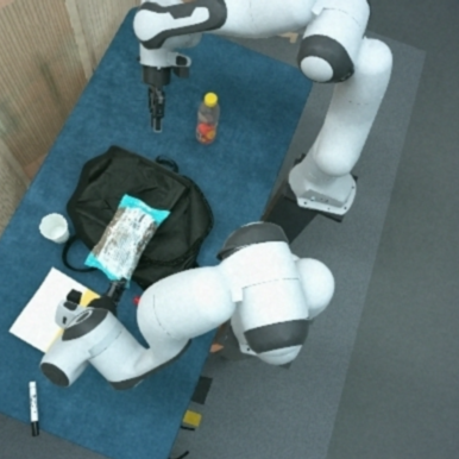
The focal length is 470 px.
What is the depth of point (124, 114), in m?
1.57
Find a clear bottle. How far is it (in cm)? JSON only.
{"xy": [205, 115], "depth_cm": 139.8}
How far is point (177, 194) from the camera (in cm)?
144.0
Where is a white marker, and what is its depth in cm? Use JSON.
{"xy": [35, 417], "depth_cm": 126.8}
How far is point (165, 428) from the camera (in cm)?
130.9
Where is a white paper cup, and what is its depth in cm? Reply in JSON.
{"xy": [50, 231], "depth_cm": 141.6}
